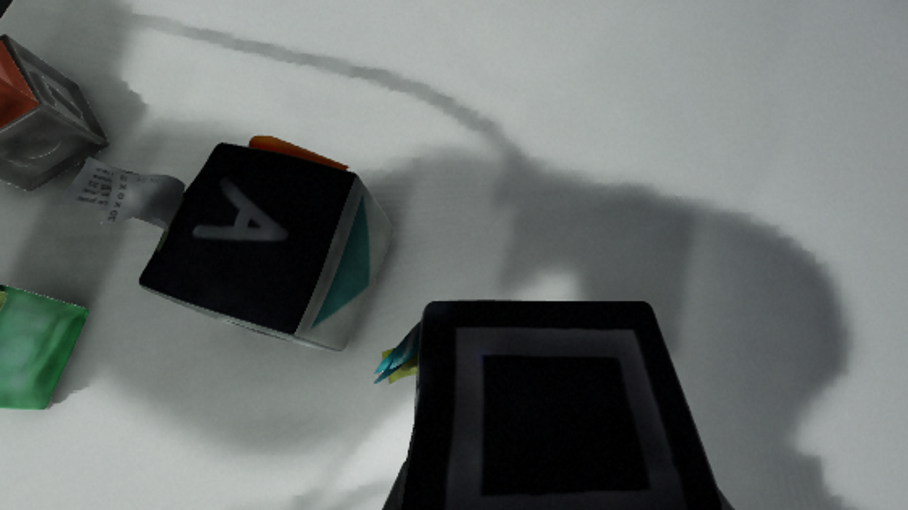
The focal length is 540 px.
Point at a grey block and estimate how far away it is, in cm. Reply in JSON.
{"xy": [15, 148], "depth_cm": 30.5}
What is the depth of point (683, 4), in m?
0.370
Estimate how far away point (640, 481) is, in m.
0.127
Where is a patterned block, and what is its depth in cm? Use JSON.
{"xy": [240, 230], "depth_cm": 23.7}
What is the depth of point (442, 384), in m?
0.147
